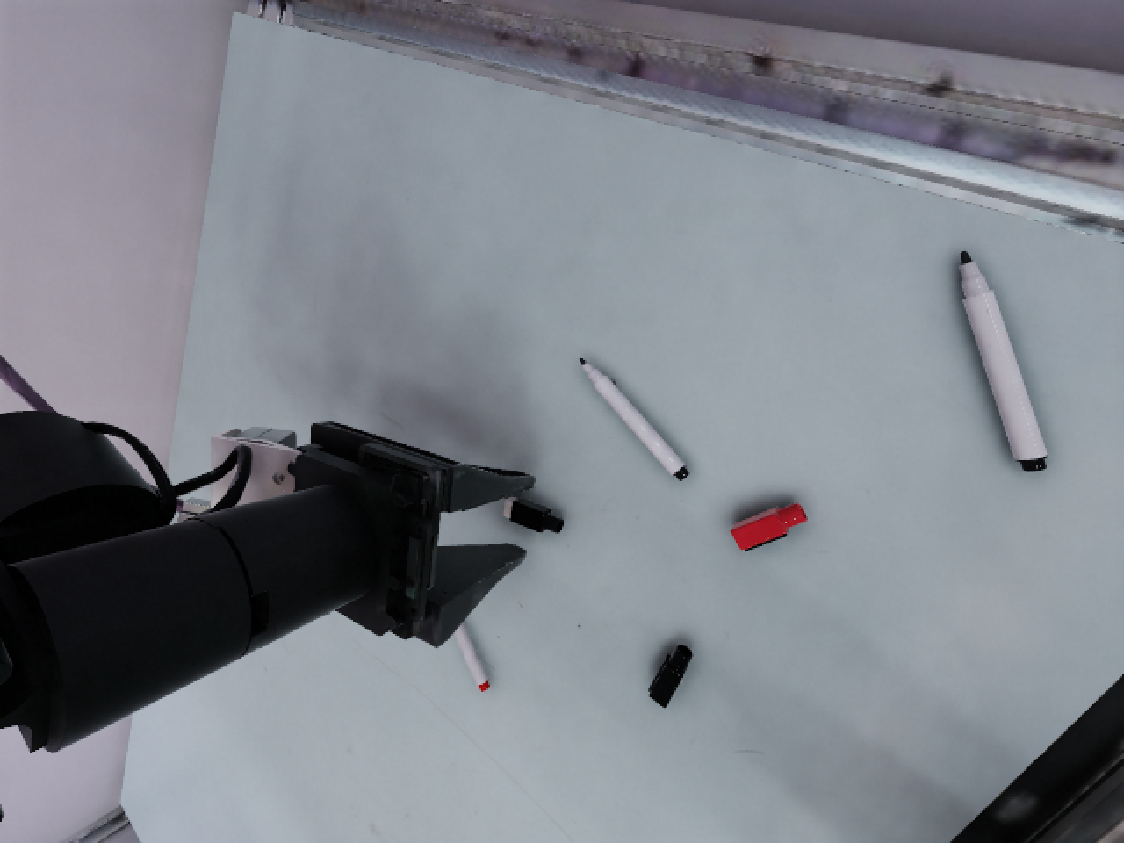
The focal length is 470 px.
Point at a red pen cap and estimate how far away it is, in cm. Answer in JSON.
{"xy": [764, 524], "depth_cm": 22.3}
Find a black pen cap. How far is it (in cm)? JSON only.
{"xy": [525, 513], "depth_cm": 29.1}
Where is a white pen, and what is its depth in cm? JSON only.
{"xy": [979, 290], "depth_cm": 18.2}
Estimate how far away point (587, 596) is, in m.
0.290
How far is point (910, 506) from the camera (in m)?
0.205
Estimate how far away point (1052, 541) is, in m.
0.184
